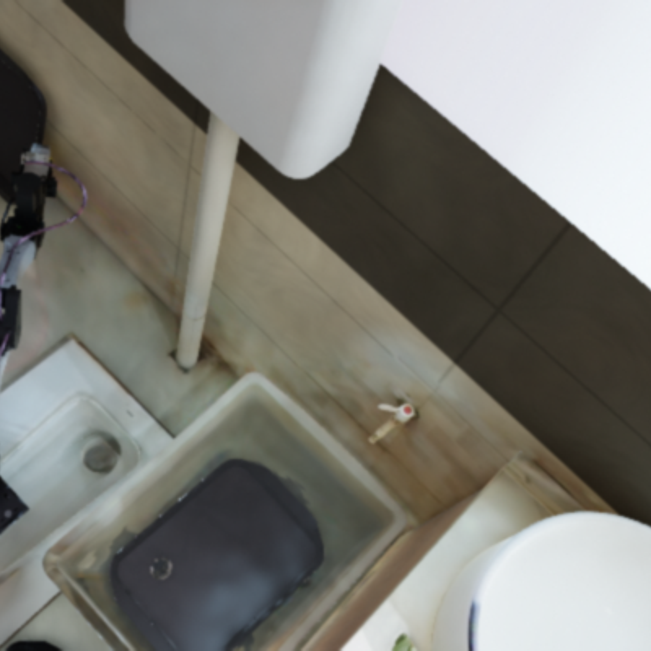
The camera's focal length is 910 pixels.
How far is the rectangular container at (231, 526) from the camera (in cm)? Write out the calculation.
Real size ≈ 45.3 cm
Edge pixels: (151, 460), (306, 634)
Apparent size = √((306 − 151)² + (634 − 460)²) = 233 px
Distance from the camera = focal length × real size / apparent size = 910 × 45.3 / 233 = 176.9 cm
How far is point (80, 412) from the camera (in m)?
2.166
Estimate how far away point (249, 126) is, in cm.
120.4
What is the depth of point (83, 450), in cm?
218.0
